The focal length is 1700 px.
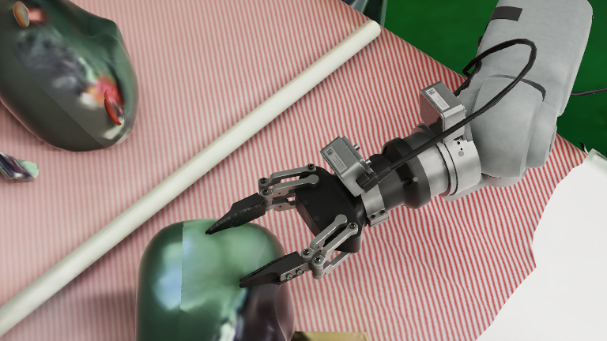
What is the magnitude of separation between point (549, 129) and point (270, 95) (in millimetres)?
375

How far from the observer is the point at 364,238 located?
1733 millimetres

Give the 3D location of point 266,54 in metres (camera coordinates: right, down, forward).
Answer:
(-0.041, -0.130, 1.896)

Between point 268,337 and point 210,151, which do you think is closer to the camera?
point 268,337

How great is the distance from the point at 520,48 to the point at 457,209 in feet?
0.676

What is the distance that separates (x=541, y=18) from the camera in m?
1.712

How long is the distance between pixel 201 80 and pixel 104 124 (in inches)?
6.59

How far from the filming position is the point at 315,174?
1.570 meters

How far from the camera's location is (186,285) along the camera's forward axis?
60.13 inches

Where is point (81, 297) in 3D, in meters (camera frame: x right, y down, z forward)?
(-0.210, 0.121, 1.607)

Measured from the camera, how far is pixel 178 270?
1.534 metres

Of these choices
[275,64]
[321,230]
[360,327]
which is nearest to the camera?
[321,230]

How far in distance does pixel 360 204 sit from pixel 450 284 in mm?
210

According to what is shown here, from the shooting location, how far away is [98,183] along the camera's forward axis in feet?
5.617

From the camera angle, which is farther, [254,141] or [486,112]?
[254,141]

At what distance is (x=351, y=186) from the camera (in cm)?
151.2

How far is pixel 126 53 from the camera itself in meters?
1.778

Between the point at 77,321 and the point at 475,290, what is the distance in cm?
40.5

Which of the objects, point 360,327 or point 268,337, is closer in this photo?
point 268,337

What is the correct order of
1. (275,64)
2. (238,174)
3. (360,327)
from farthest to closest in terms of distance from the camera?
(275,64) → (238,174) → (360,327)

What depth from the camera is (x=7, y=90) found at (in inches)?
66.04

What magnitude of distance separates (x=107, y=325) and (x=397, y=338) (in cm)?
28.2

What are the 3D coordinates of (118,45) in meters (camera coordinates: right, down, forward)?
(-0.191, -0.129, 1.758)
